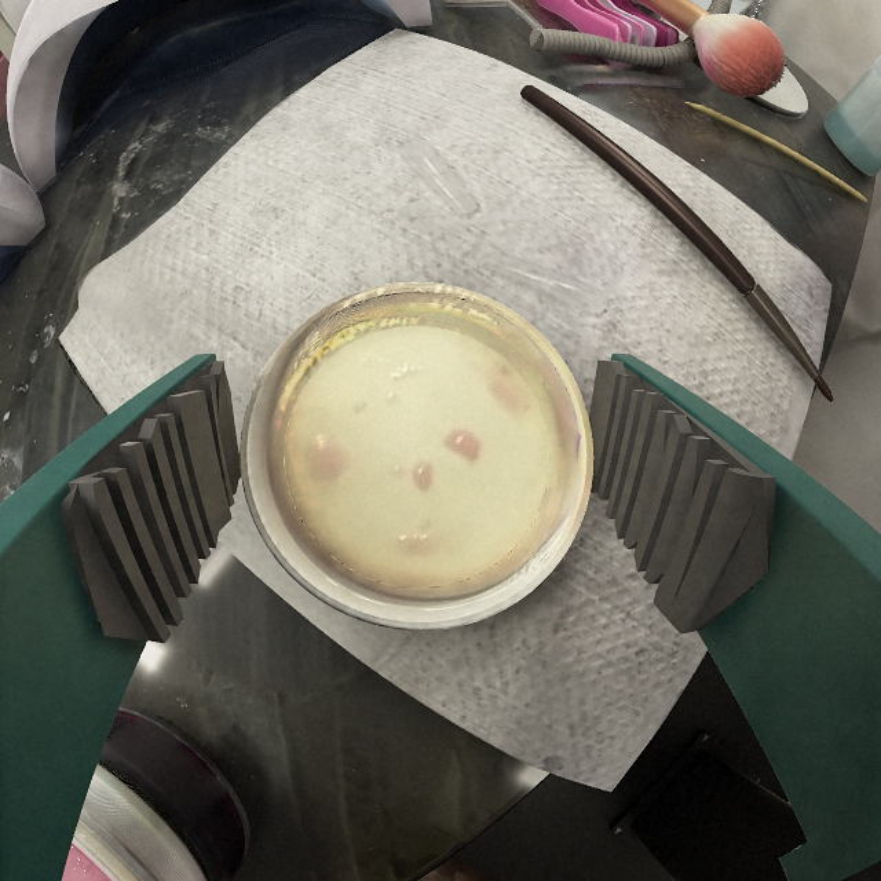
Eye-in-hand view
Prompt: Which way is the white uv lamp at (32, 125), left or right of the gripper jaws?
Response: left

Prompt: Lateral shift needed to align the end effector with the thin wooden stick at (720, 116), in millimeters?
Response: right by 140

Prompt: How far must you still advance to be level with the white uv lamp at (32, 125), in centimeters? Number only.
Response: 7.5

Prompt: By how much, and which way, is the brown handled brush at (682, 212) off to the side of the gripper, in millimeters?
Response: right by 87

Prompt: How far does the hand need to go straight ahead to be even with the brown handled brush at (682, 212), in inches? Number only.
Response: 2.4

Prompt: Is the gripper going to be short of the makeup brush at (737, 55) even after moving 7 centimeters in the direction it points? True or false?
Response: True.

